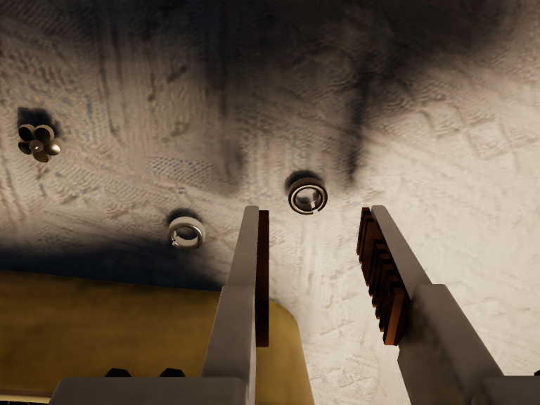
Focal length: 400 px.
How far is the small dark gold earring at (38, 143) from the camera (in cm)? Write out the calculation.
Real span ~ 1.2 cm
Edges: (18, 143), (61, 143)
Span in pixels = 61 - 18 = 43 px
Depth = focal length * real span / span in pixels = 400 * 1.2 / 43 = 11.2 cm
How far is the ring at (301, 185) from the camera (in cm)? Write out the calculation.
Real span ~ 1.3 cm
Edges: (287, 196), (327, 196)
Span in pixels = 327 - 287 = 40 px
Depth = focal length * real span / span in pixels = 400 * 1.3 / 40 = 13.0 cm
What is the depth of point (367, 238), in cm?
11.1
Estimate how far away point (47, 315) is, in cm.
14.0
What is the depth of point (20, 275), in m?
0.15
